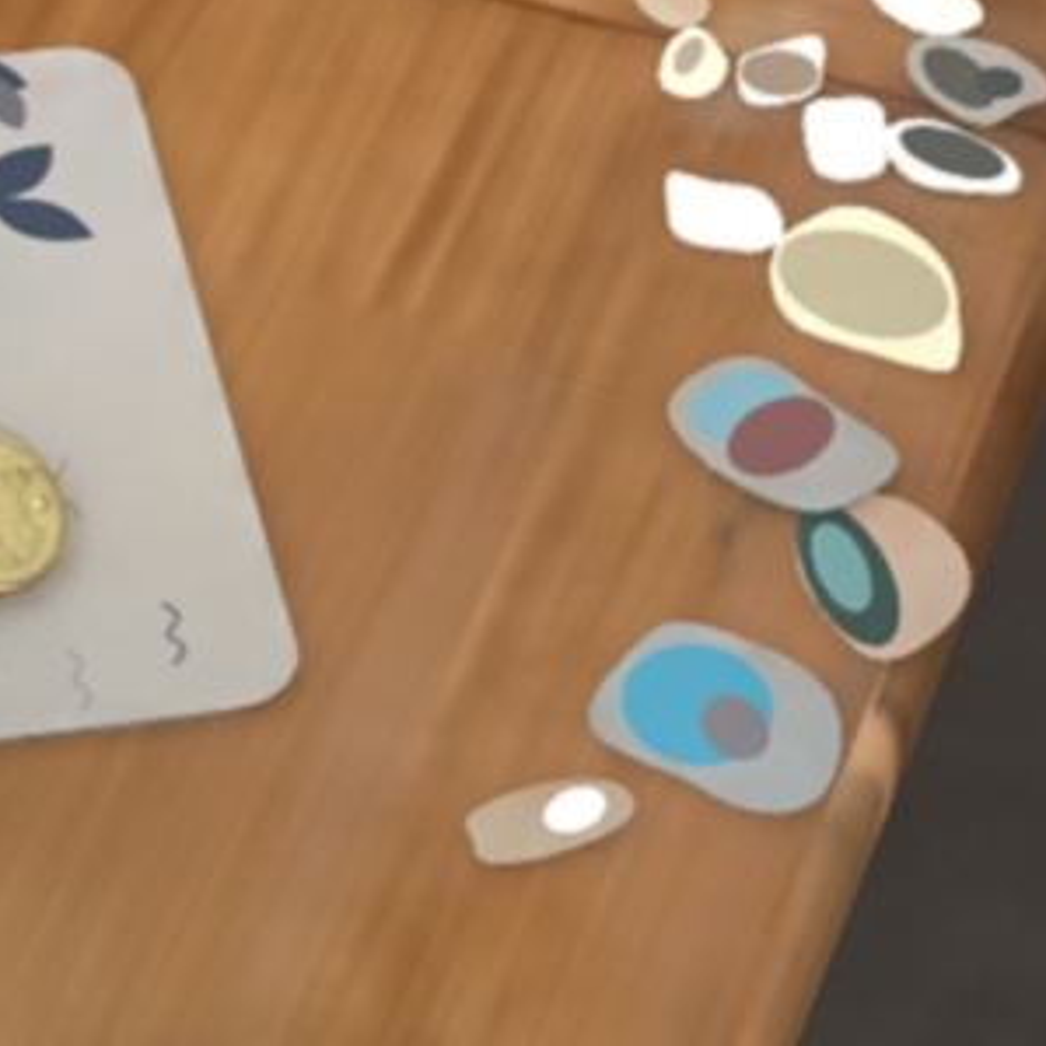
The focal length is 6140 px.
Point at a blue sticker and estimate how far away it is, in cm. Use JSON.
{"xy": [746, 694], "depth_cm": 162.3}
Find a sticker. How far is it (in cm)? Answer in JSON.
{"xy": [914, 299], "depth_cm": 173.3}
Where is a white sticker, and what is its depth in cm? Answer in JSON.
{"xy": [739, 208], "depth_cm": 176.2}
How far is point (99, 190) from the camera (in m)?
1.771
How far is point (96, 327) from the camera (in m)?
1.729
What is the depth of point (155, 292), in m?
1.739
